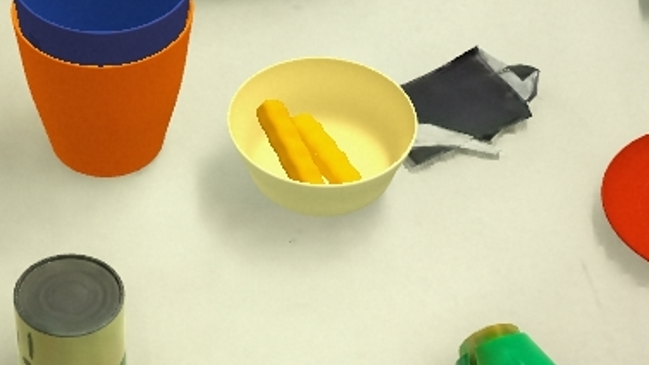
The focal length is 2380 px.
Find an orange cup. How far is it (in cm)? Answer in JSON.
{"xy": [90, 107], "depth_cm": 101.2}
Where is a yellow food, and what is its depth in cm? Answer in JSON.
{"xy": [303, 173], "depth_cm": 102.8}
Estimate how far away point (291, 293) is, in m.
1.005
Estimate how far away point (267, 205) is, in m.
1.044
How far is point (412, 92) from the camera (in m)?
1.096
